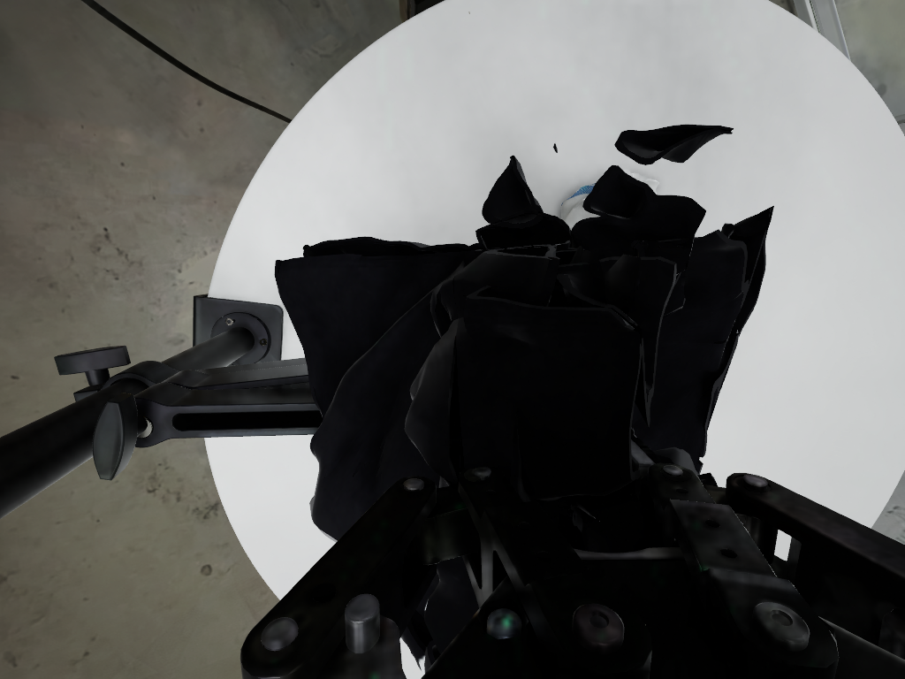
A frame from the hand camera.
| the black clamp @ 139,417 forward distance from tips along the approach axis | 38 millimeters |
